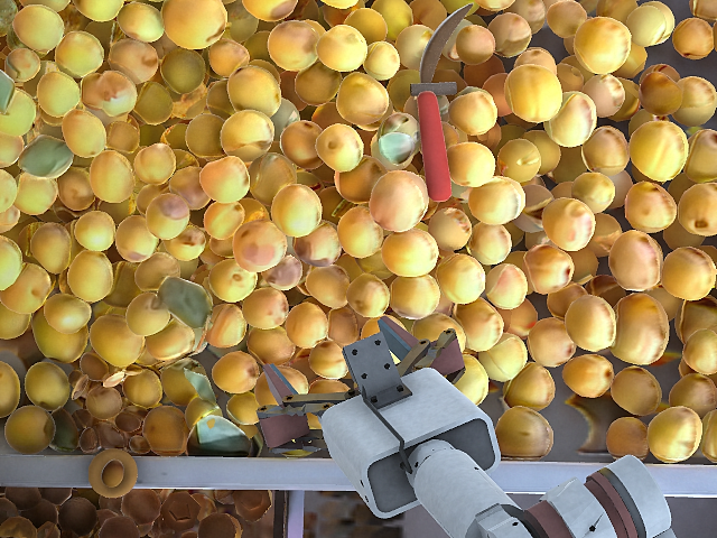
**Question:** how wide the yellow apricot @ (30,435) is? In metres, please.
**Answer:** 0.04 metres

